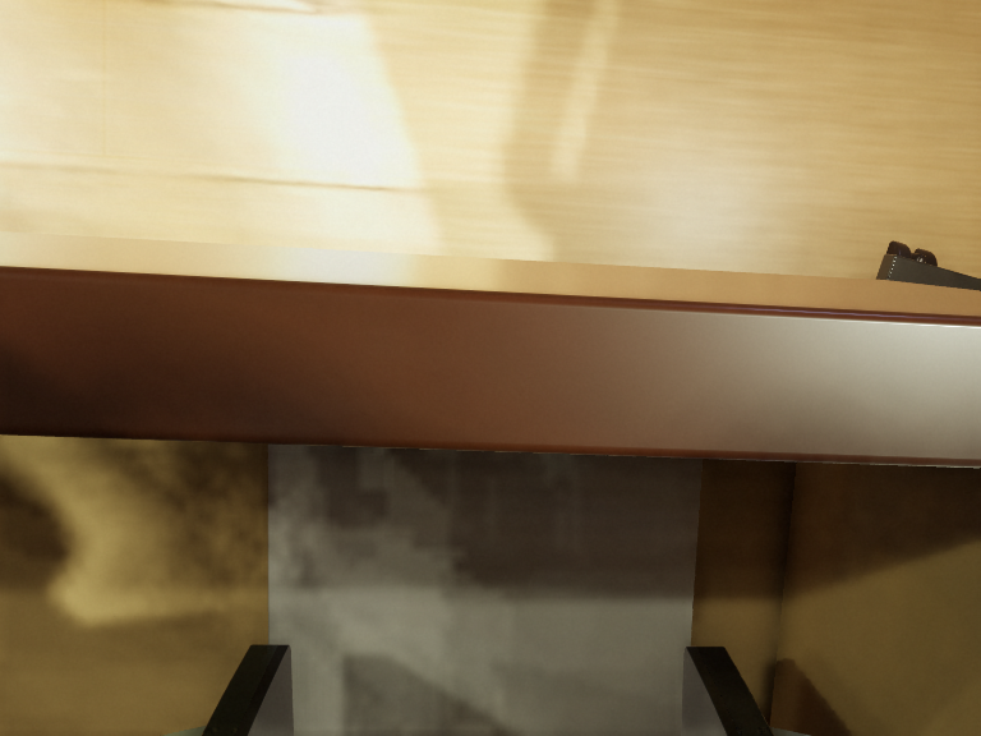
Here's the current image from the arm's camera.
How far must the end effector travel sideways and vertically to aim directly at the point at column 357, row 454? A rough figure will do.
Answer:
Left: 3 cm, up: 4 cm.
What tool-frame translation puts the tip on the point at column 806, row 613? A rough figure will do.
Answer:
Right: 6 cm, up: 1 cm, forward: 1 cm.
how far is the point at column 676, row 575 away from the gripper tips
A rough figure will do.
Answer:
4 cm.
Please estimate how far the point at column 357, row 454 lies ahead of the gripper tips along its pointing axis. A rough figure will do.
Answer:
1 cm.
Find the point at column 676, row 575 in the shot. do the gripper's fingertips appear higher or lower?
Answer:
Lower.
